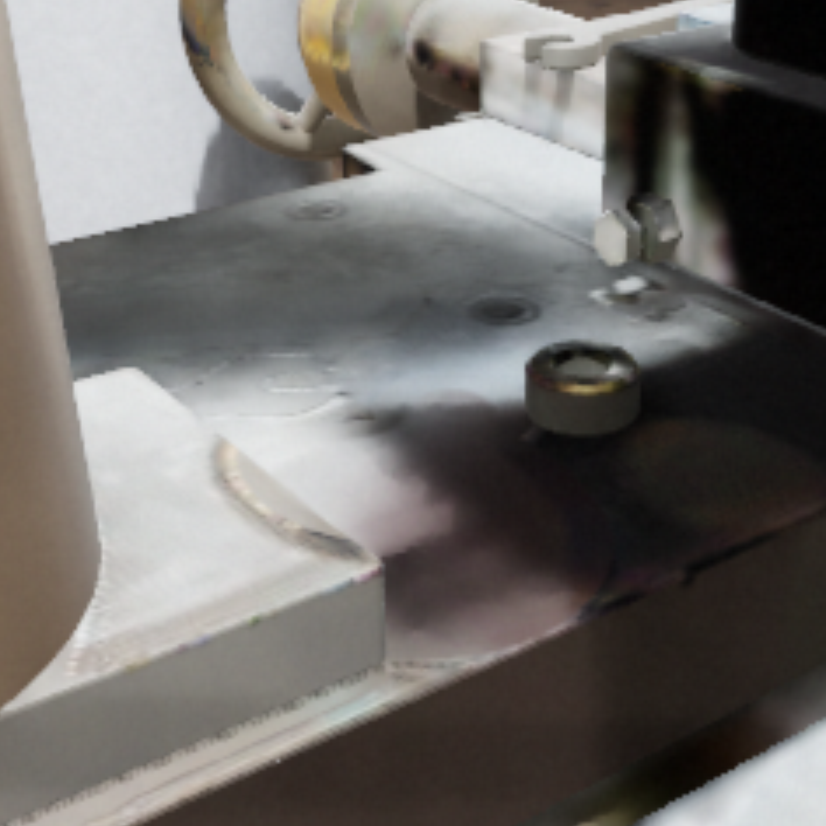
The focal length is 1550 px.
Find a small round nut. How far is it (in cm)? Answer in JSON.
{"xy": [600, 379], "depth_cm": 24.5}
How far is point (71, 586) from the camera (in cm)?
17.2
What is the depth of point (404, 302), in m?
0.29
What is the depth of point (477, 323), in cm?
28.7
